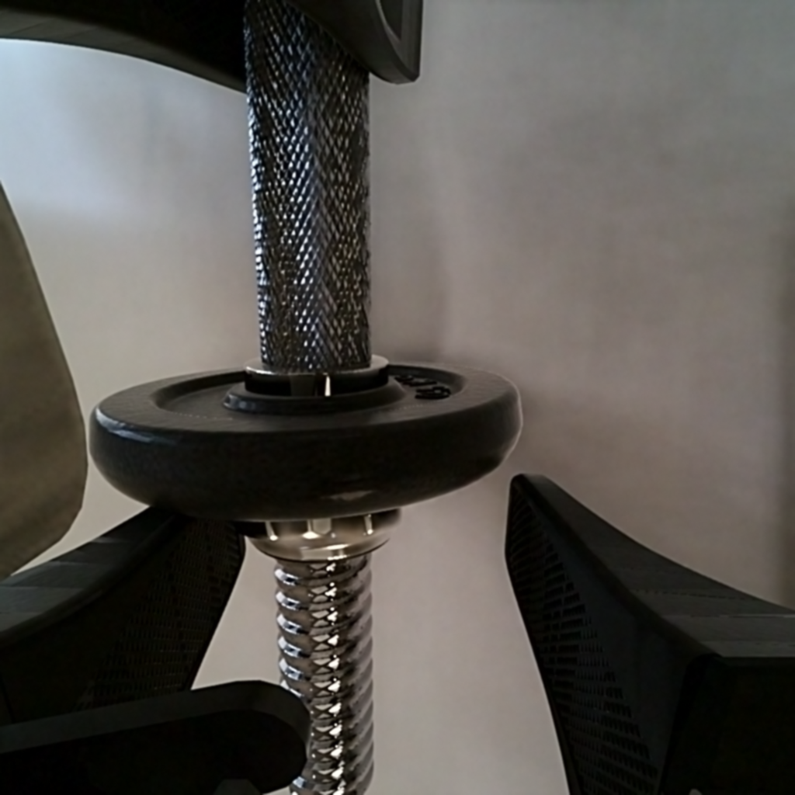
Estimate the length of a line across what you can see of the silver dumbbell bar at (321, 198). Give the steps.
Actual size ≈ 2.4 cm
Opposite edges: (253, 198), (370, 198)
Size in the image = 370 − 253 = 117 px
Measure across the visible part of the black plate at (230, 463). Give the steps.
Actual size ≈ 7.8 cm
Opposite edges: (89, 451), (520, 433)
Size in the image = √((520 − 89)² + (451 − 433)²) = 431 px
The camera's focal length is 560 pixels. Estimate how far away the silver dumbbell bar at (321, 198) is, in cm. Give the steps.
Distance from the camera = focal length × actual size / size in the image = 560 × 2.4 / 117 = 11.5 cm
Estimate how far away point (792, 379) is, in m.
0.13
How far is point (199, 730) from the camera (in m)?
0.04
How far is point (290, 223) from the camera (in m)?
0.11
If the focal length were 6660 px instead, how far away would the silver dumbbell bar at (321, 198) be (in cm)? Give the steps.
Distance from the camera = focal length × actual size / size in the image = 6660 × 2.4 / 117 = 136.6 cm
